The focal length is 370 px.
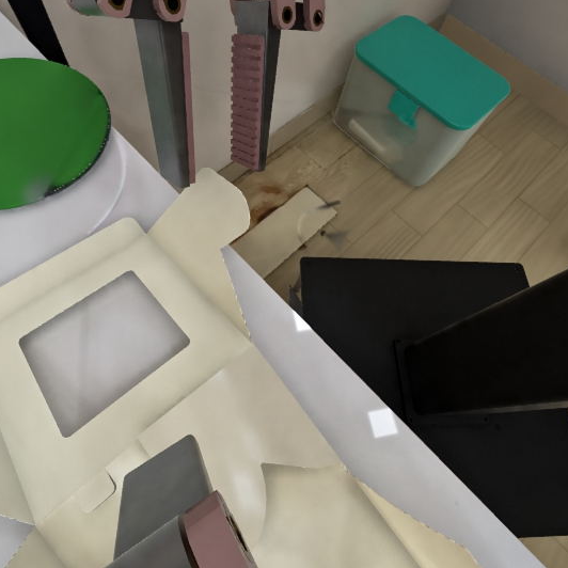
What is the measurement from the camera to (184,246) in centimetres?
22.8

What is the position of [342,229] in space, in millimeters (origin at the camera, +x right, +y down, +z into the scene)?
(203, -196, 1312)

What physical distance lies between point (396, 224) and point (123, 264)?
123.4cm

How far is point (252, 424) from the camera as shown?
18.7 centimetres

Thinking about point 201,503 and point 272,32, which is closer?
point 201,503

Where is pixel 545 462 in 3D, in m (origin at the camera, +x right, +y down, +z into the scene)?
(0.522, 0.357, 0.784)

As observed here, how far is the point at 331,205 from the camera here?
4.406ft

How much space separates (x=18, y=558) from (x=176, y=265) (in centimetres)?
16.0

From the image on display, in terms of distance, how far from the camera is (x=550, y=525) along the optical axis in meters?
0.742

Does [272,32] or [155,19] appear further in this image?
[272,32]

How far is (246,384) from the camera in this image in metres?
0.194

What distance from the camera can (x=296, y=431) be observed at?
0.194 m

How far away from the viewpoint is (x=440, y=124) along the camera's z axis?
116.8 centimetres

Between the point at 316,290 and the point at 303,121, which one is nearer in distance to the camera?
the point at 316,290

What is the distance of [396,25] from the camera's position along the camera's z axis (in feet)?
4.204

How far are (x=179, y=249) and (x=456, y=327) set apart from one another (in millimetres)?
541

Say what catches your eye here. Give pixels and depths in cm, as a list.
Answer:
- pale beige rectangular slab [305,204]: 131.9 cm
- teal bin lid [476,87]: 121.2 cm
- translucent plastic bin [384,106]: 126.6 cm
